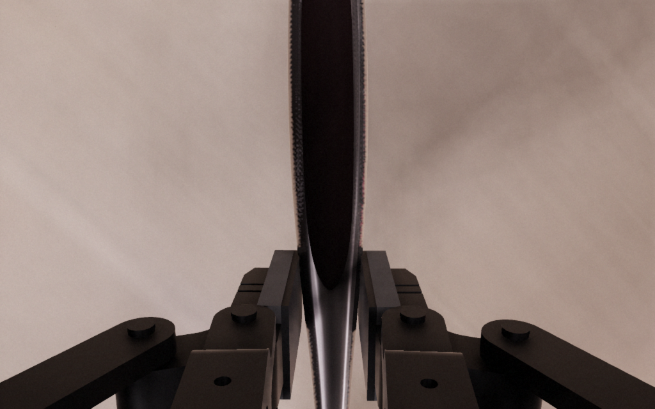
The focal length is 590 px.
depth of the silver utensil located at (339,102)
13.4 centimeters
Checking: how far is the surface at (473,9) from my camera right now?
20.9 centimeters
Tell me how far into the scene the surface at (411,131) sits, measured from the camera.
22.1 centimeters
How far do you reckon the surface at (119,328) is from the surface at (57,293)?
14.9 centimeters
